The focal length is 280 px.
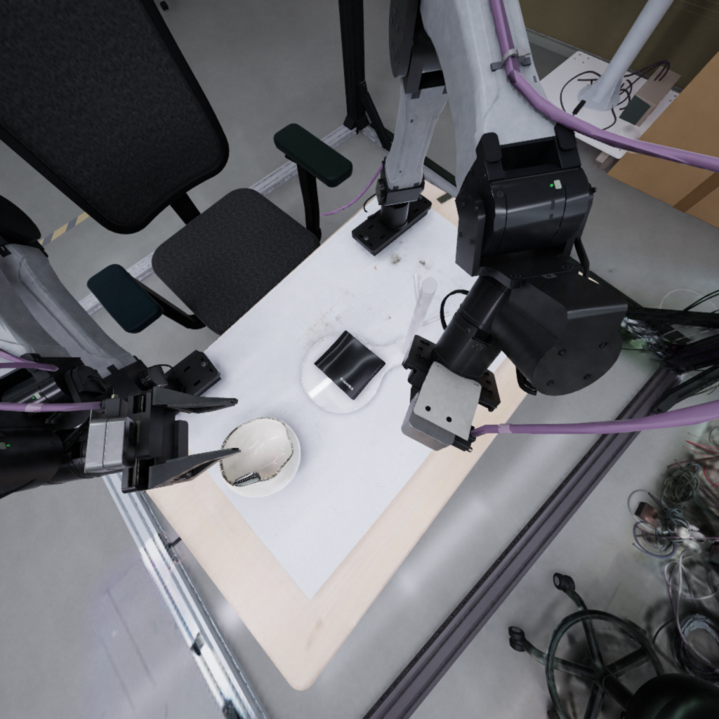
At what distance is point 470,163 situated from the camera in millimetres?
210

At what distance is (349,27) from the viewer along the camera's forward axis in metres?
1.300

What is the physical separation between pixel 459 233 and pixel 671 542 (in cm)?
147.9

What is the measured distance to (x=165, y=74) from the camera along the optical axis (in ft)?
2.437

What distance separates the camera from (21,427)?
0.262 metres

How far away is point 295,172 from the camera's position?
1637 millimetres

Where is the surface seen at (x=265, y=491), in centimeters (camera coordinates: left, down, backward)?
(15.2, 21.3, -45.4)

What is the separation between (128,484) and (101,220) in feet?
2.936

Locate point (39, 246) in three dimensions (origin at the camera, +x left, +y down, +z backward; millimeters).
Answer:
(458, -162, -401)

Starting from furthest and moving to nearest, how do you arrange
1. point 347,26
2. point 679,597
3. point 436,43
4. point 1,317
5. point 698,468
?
point 347,26
point 698,468
point 679,597
point 1,317
point 436,43

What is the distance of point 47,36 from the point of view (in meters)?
0.609

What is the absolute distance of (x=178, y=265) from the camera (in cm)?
94.4

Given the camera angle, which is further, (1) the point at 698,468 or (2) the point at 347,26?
(2) the point at 347,26

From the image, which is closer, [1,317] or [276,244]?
[1,317]

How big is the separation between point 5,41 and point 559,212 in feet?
3.594

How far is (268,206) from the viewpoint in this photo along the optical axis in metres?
1.009

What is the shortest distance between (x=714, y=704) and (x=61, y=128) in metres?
1.901
